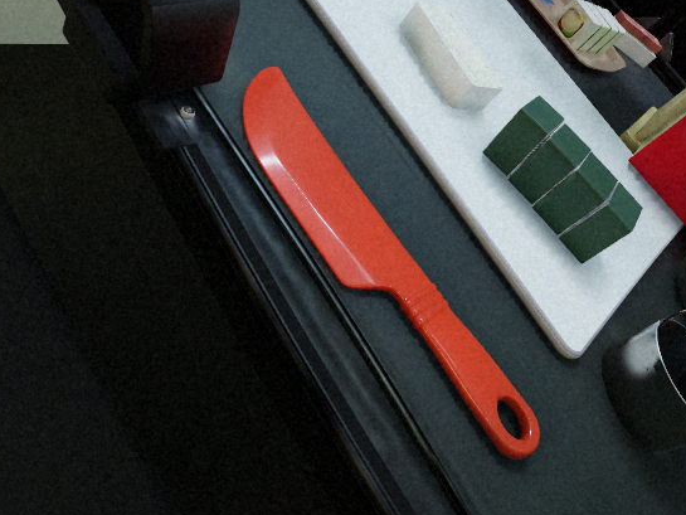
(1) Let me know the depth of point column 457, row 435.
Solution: 8.3 inches.
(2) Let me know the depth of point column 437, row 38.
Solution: 12.7 inches.
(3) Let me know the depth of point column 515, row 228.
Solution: 11.5 inches.
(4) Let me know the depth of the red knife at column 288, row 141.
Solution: 9.4 inches.
